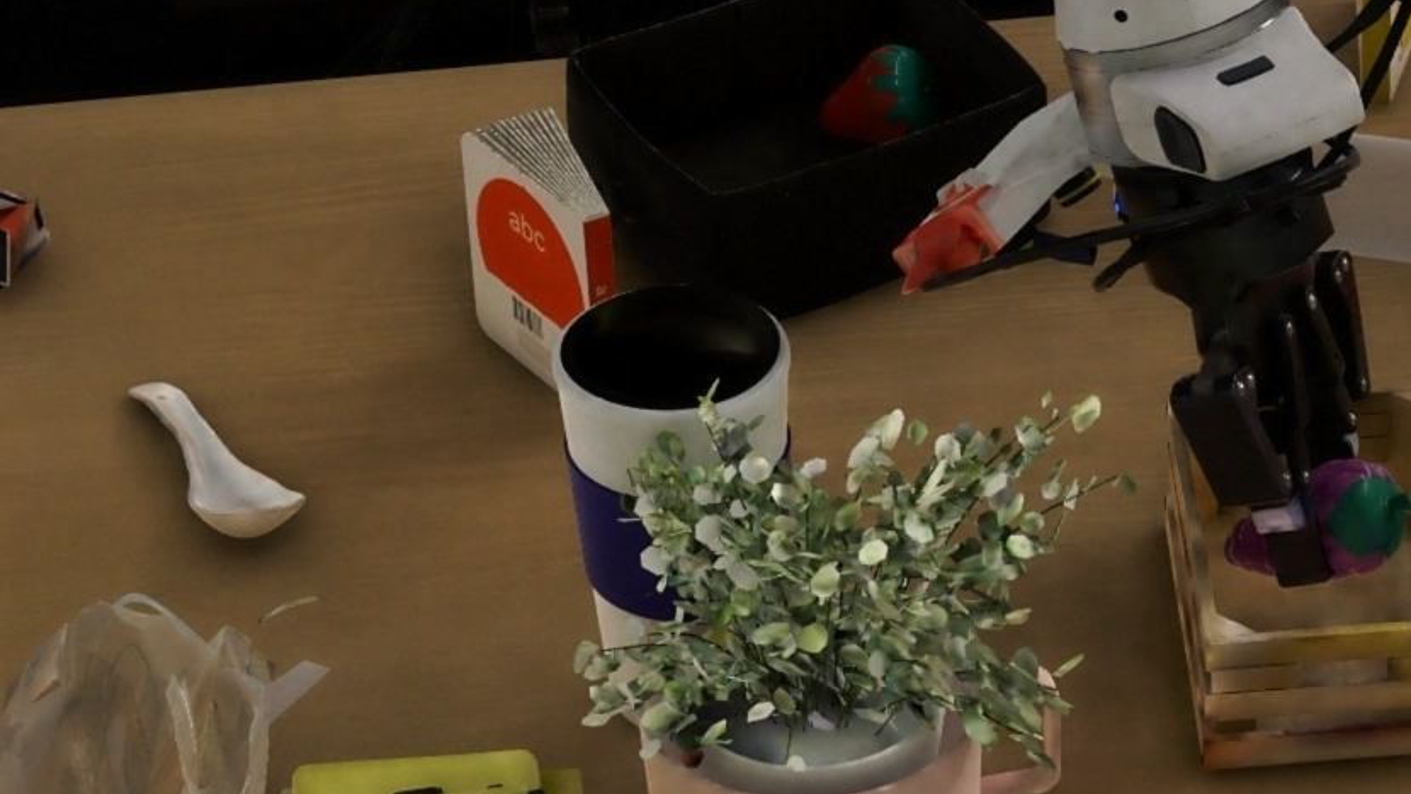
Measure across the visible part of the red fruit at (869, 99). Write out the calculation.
Physical size: about 5.3 cm
Opposite edges: (819, 118), (934, 76)
Apparent size = sqrt((934 - 819)^2 + (118 - 76)^2) = 122 px
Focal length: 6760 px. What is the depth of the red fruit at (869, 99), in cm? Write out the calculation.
Depth = focal length * physical size / apparent size = 6760 * 5.3 / 122 = 293.7 cm
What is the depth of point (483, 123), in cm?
295.1
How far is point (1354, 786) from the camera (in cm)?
256.0
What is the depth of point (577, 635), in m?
2.65
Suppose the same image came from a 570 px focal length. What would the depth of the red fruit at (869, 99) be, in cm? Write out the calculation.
Depth = focal length * physical size / apparent size = 570 * 5.3 / 122 = 24.8 cm
